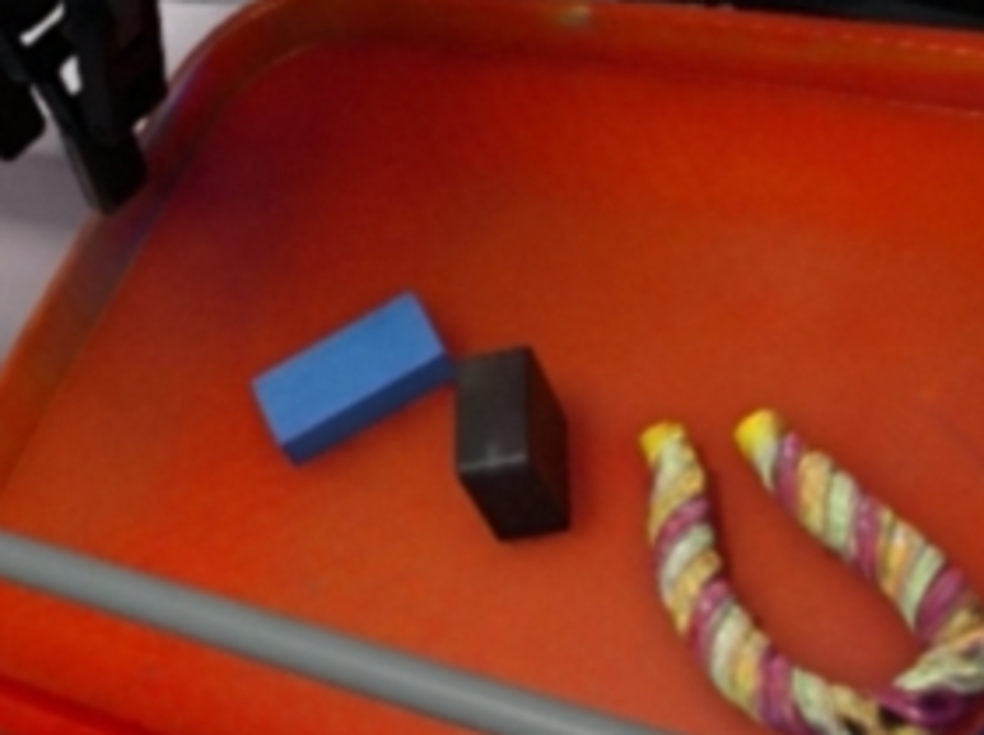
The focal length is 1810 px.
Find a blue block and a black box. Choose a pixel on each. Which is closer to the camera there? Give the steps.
Blue block: at (316, 418), depth ≈ 56.8 cm
Black box: at (495, 418), depth ≈ 51.0 cm
Compare the depths: 51.0 < 56.8
Closer to the camera: black box
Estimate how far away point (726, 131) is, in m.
0.58
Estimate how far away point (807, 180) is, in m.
0.56
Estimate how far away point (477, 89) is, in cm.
63.3
